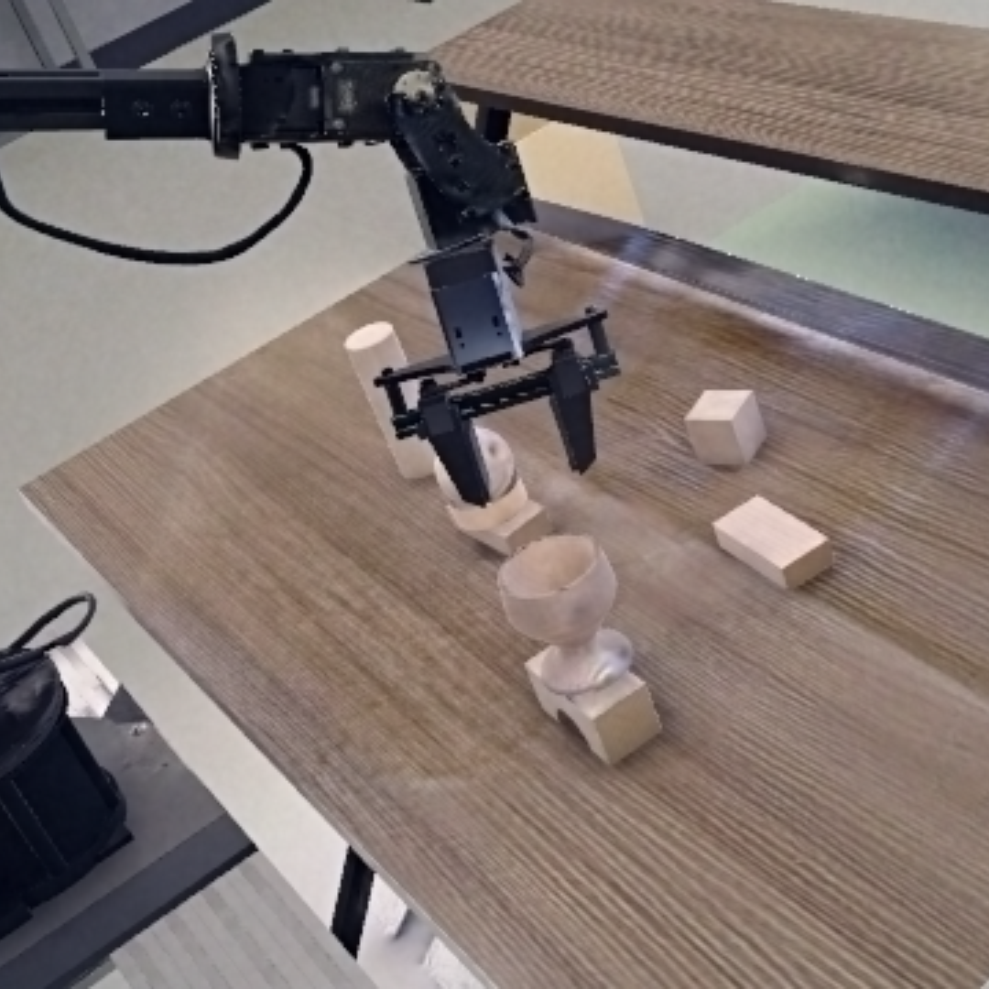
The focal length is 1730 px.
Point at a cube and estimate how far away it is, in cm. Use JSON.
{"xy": [732, 416], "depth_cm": 91.7}
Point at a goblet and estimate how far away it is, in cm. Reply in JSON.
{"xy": [556, 575], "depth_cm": 77.1}
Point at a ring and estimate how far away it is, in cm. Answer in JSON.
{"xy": [471, 515], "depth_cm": 92.4}
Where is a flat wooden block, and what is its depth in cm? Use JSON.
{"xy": [767, 537], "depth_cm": 84.4}
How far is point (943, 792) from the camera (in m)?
0.691
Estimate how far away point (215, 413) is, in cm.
119.2
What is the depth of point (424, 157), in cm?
69.7
